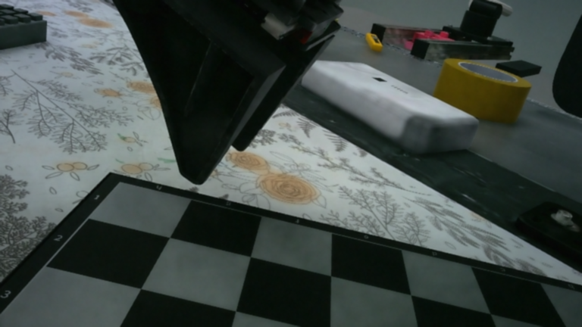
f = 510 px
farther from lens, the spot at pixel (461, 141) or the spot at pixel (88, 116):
The spot at pixel (461, 141)
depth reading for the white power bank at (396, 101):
0.48 m
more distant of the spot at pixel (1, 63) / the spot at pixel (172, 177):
The spot at pixel (1, 63)
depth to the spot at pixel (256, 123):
0.28 m
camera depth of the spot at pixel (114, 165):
0.31 m
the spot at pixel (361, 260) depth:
0.24 m
